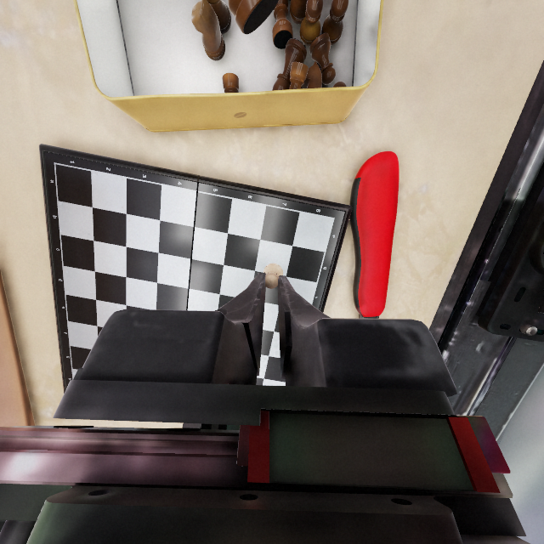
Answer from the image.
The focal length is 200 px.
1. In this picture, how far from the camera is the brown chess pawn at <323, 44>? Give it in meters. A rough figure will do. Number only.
0.15
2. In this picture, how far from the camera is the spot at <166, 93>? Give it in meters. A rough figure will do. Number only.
0.18
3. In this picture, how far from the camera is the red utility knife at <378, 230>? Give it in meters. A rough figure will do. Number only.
0.19
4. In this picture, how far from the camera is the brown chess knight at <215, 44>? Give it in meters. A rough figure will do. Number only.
0.15
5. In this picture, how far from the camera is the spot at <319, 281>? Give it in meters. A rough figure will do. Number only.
0.21
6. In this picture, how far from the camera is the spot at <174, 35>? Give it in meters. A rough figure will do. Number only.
0.17
